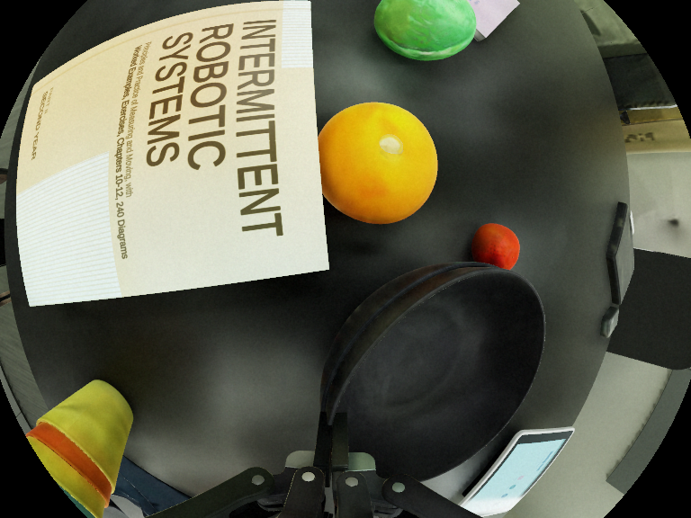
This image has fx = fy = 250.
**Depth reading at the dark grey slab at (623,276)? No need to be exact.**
33 cm.

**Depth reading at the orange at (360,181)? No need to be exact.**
12 cm.

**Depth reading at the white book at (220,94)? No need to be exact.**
10 cm.

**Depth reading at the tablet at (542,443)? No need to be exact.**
26 cm.

